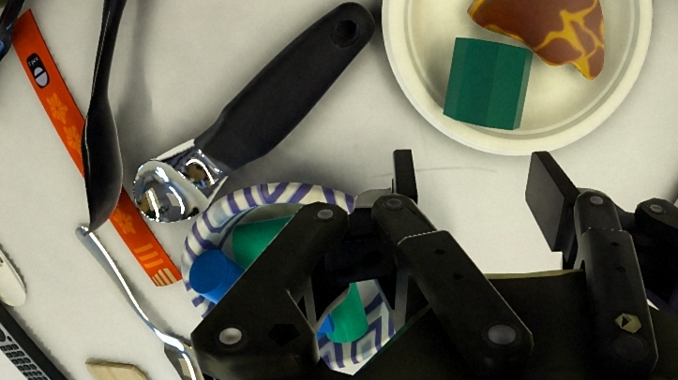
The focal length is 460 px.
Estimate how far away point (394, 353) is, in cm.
8.0
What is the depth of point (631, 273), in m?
0.085
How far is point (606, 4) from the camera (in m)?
0.231
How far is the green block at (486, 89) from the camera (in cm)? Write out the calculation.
Real size ~ 4.0 cm
Endpoints: (480, 126), (494, 42)
Size in the image = sqrt((494 - 480)**2 + (126 - 42)**2) = 85 px
Depth = focal length * real size / size in the image = 460 * 4.0 / 85 = 21.6 cm
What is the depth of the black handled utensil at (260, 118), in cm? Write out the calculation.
Real size ~ 3.4 cm
Endpoints: (239, 92), (280, 142)
Size in the image = sqrt((280 - 239)**2 + (142 - 92)**2) = 65 px
Depth = focal length * real size / size in the image = 460 * 3.4 / 65 = 24.1 cm
